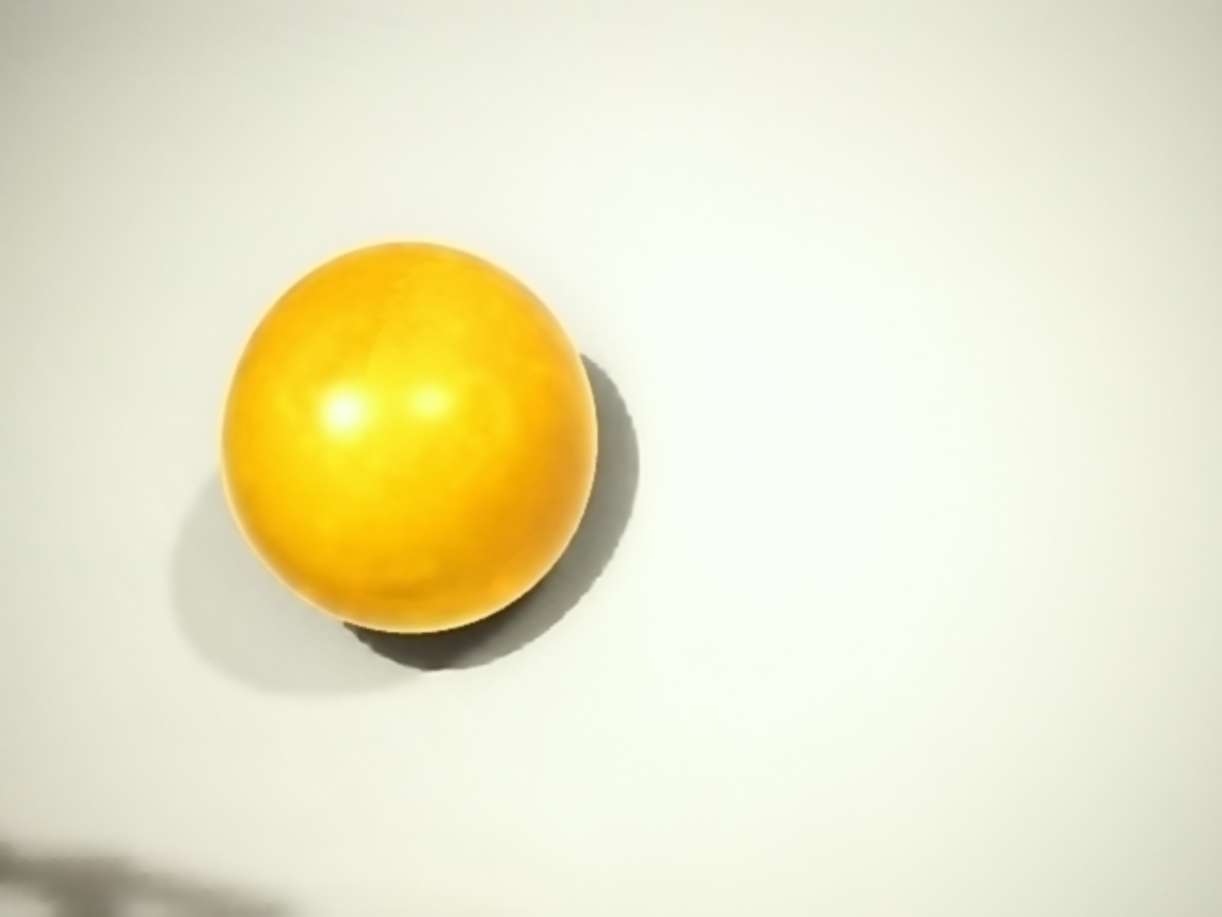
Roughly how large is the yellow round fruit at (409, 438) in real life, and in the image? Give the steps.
Real span ≈ 5.9 cm
Endpoints: (349, 622), (471, 254)
Apparent span = sqrt((471 - 349)^2 + (622 - 254)^2) = 388 px
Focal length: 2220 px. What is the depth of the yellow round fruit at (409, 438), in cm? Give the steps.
Distance = focal length * real span / apparent span = 2220 * 5.9 / 388 = 33.8 cm
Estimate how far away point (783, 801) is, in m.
0.319
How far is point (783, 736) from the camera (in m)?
0.325
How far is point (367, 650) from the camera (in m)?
0.361
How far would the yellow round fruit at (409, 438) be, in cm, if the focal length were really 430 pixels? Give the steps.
Distance = focal length * real span / apparent span = 430 * 5.9 / 388 = 6.5 cm
